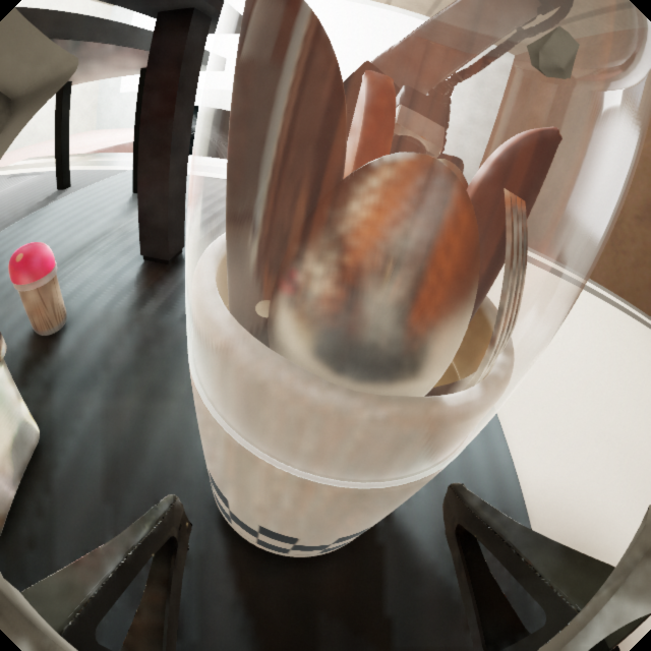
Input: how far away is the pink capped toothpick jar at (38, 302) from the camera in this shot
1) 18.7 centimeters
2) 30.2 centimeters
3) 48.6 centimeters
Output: 1
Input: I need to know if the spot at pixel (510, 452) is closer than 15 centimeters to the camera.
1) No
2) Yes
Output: 1
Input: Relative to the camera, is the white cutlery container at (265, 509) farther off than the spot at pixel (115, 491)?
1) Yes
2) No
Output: 2
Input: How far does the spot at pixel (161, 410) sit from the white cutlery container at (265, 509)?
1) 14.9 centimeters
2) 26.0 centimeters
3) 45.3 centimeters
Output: 1
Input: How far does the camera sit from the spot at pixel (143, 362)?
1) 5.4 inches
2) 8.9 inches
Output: 2
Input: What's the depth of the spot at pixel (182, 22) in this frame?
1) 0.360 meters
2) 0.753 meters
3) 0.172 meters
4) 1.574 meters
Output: 3
